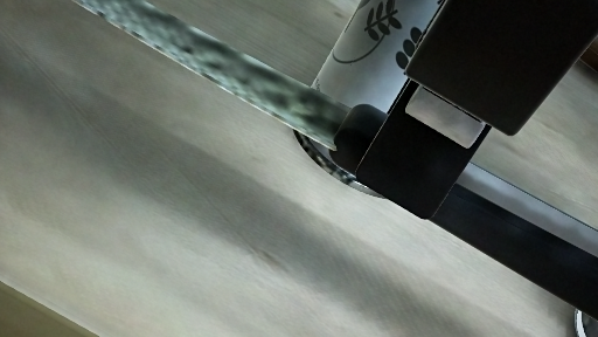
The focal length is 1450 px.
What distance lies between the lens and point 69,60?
43.1 centimetres

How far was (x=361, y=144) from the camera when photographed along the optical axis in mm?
351

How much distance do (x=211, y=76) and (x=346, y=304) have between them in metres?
0.081

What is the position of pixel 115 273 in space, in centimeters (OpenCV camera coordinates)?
(-4.6, 2.6, 36.5)

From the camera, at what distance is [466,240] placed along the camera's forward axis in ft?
1.162

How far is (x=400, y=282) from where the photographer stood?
16.46 inches

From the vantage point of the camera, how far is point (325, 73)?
44.9cm

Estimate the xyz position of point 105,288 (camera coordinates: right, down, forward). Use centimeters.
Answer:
(-4.8, 3.0, 35.9)

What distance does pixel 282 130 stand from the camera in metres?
0.454

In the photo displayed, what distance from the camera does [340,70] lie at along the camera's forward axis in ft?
1.444

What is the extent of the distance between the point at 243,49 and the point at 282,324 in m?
0.132

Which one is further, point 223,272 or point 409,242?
point 409,242

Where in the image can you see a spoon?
(249,84)

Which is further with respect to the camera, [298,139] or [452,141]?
[298,139]

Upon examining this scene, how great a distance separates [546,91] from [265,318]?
0.122m

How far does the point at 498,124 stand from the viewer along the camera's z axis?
30.1 centimetres
